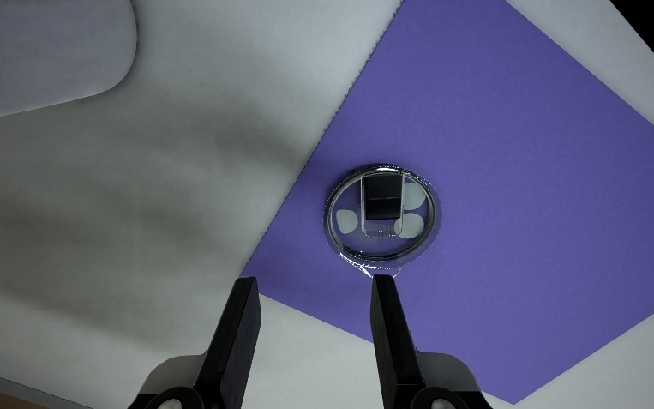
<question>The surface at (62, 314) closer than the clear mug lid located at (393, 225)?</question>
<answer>no</answer>
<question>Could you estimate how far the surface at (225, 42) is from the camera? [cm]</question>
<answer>17.5 centimeters</answer>
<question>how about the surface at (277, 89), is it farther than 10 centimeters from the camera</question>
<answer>yes</answer>
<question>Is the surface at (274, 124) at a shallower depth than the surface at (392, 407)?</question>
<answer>no</answer>
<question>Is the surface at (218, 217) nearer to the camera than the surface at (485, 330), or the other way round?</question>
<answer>the surface at (218, 217)</answer>
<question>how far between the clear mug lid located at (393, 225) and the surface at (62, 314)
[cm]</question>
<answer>31.1 centimeters</answer>
